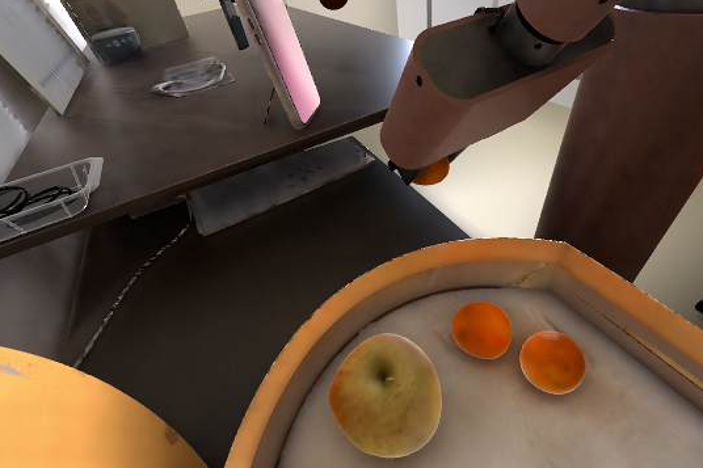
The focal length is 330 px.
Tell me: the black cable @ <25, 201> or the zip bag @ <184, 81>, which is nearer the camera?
I'd say the black cable.
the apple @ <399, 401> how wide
My estimate is 72 mm.
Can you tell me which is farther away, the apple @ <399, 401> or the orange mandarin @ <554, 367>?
The orange mandarin is the farther one.
